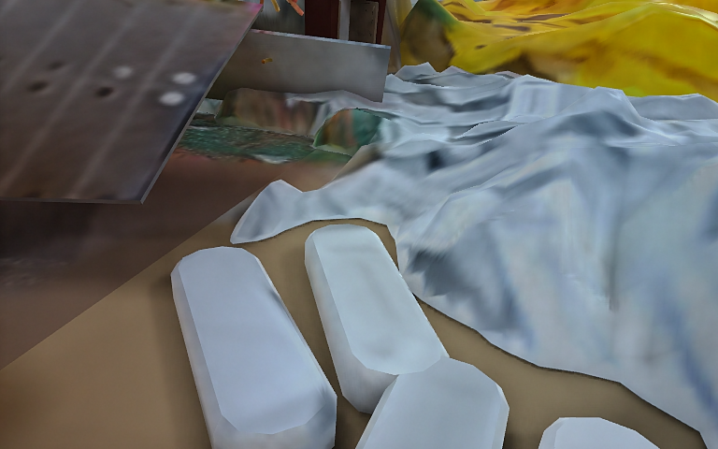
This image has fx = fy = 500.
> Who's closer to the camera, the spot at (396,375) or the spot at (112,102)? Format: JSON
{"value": "spot at (396,375)"}
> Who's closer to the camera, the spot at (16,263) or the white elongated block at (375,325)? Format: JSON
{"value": "white elongated block at (375,325)"}
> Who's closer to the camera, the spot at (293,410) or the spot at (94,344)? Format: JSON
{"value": "spot at (293,410)"}
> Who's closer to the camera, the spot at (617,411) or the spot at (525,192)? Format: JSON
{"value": "spot at (617,411)"}
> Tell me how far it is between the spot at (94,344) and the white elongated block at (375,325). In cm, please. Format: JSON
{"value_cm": 5.3}
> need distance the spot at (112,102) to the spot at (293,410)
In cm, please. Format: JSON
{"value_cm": 8.9}
